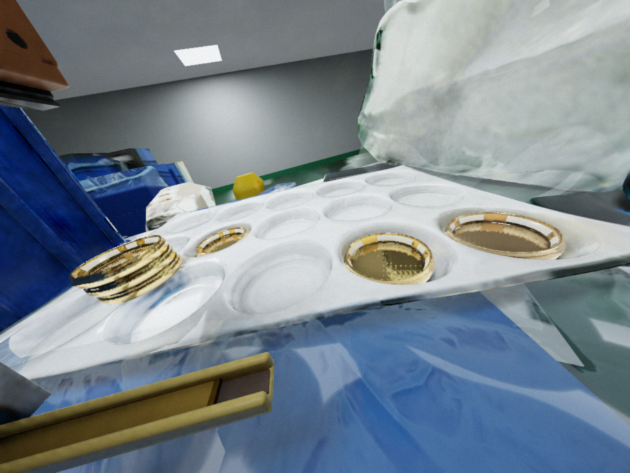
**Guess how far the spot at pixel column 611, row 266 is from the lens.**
9.5 centimetres

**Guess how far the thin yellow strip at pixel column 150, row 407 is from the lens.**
4.2 centimetres

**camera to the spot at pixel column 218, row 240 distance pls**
26.7 centimetres

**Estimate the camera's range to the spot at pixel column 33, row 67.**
6.2 centimetres

